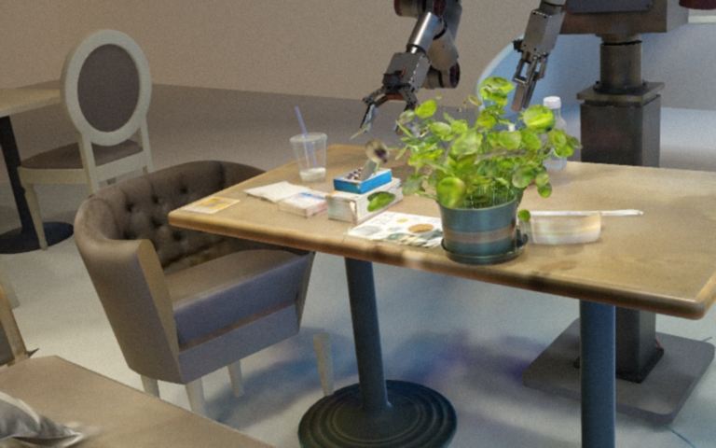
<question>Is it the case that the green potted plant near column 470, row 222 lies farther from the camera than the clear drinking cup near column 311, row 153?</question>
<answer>No.</answer>
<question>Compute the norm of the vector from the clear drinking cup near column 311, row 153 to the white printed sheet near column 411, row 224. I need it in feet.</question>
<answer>1.4 feet.</answer>
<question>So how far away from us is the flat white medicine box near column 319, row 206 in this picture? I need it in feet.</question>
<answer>5.6 feet.</answer>
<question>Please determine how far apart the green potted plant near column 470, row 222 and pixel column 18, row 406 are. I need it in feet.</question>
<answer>2.6 feet.</answer>
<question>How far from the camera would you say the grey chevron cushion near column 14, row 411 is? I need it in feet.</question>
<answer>4.0 feet.</answer>
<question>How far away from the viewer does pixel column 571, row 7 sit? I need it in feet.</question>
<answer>6.4 feet.</answer>
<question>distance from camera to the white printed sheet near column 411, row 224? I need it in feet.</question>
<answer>5.2 feet.</answer>
